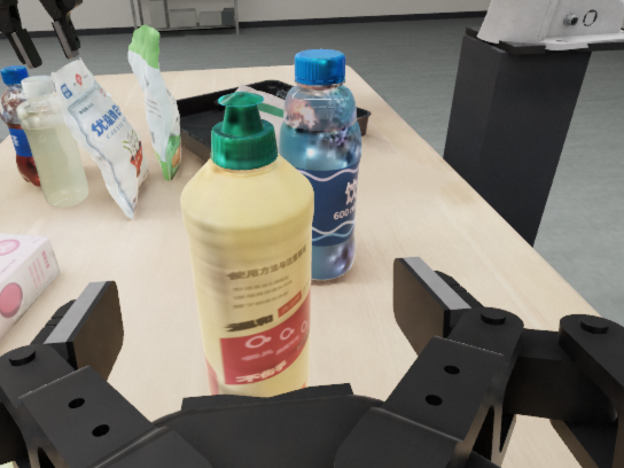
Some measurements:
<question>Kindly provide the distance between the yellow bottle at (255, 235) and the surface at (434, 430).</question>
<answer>13.0 cm</answer>
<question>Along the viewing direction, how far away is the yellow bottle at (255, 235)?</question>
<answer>18.8 cm</answer>
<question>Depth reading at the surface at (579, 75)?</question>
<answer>75.5 cm</answer>
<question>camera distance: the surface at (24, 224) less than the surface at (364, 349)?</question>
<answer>No</answer>
